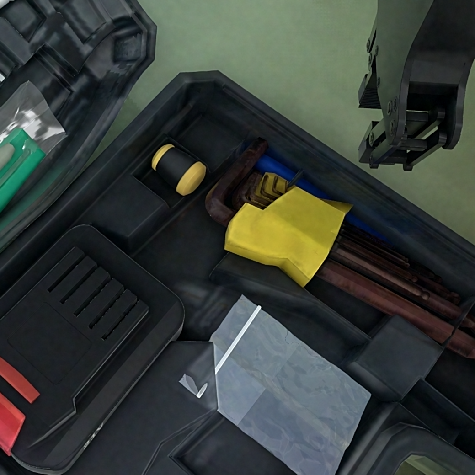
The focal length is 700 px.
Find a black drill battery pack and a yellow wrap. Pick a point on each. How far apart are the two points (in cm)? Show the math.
Black drill battery pack: pixel (117, 324), depth ≈ 32.5 cm
Yellow wrap: pixel (311, 235), depth ≈ 34.5 cm
Offset in the image plane ≈ 10.1 cm
Depth offset = 34.5 - 32.5 = 2.0 cm
Straight-line distance = sqrt(offset in the image plane^2 + depth offset^2) = sqrt(10.1^2 + 2.0^2) = 10.3 cm
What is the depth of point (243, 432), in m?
0.338
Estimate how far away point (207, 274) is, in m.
0.371
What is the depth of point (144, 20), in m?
0.380
